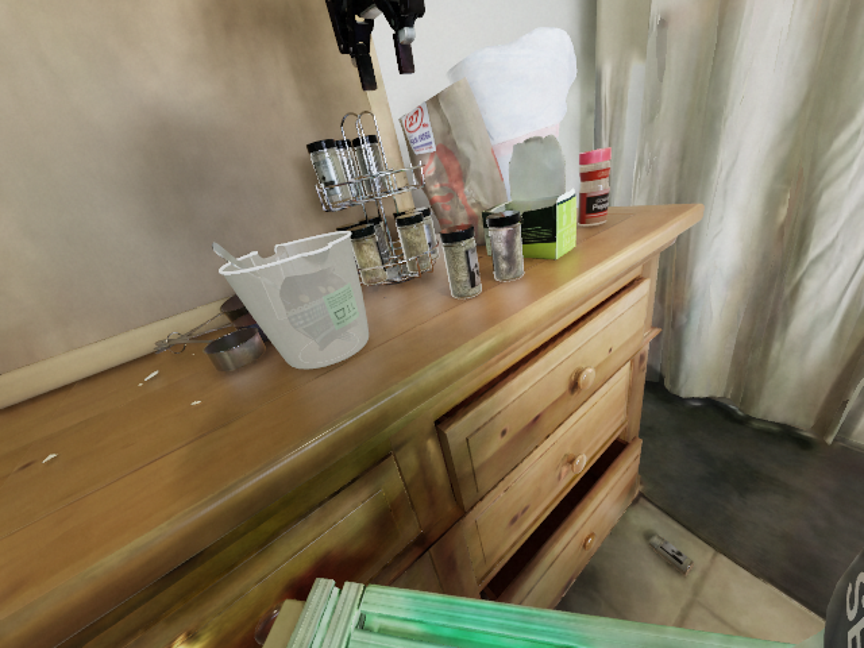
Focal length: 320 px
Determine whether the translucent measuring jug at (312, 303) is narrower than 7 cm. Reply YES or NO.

NO

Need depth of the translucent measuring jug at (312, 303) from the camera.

29.3 cm

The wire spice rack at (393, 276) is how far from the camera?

56.5 cm

